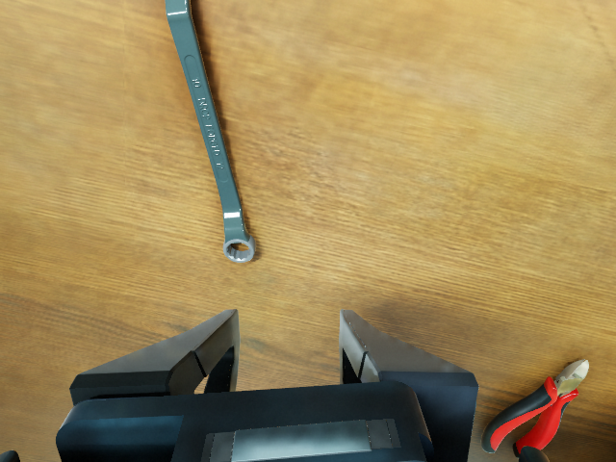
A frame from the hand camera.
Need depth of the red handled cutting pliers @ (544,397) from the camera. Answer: approximately 0.338 m
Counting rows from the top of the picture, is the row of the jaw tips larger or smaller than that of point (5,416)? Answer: smaller
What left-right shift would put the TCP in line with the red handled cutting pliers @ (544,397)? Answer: 0.170 m right
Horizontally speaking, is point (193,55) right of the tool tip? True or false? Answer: false
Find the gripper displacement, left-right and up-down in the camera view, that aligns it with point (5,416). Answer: 0.236 m left, 0.185 m down
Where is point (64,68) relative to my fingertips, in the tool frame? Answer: 0.108 m left, 0.085 m up, 0.088 m forward
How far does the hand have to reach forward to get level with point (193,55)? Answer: approximately 0.072 m
